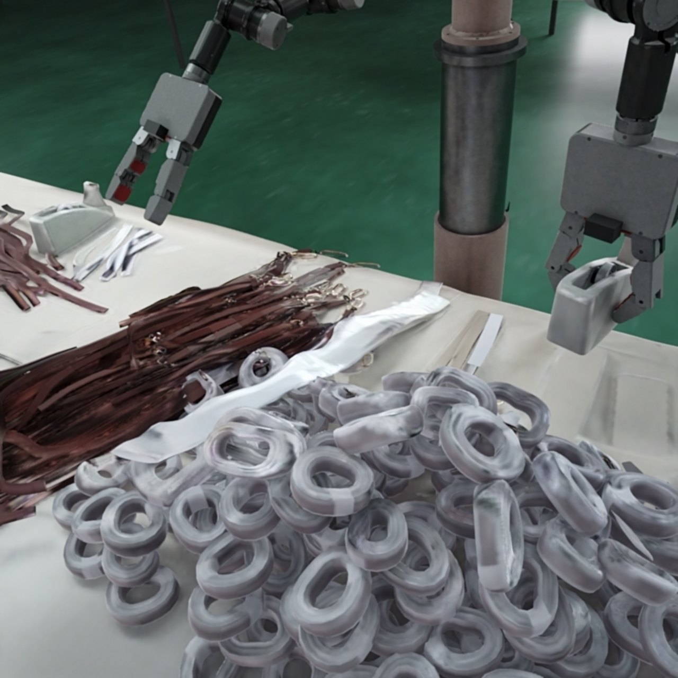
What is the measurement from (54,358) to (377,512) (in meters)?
0.714

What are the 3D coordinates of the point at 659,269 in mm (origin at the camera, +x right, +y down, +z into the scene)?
(431, -93, 840)

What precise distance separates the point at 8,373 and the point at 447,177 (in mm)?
899

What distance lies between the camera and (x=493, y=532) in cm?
61.1

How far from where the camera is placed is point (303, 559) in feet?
2.550

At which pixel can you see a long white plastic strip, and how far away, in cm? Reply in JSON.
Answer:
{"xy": [347, 345], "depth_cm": 106.2}

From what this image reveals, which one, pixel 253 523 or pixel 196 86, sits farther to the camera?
pixel 196 86

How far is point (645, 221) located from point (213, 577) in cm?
67.9

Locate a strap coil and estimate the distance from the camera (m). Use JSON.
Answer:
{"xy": [454, 427], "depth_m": 0.692}

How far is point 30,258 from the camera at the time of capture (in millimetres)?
1497

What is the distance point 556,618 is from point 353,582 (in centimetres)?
20.8

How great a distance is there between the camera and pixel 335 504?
2.152ft

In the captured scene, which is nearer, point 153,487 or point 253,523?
point 253,523

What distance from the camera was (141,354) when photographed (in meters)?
1.086

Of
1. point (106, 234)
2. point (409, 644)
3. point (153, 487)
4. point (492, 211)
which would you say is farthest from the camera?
point (106, 234)

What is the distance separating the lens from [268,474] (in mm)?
685

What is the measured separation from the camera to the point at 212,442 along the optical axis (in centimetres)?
73.1

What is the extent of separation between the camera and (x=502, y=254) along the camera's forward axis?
134.8cm

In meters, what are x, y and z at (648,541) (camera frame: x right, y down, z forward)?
(0.352, 0.230, 0.711)
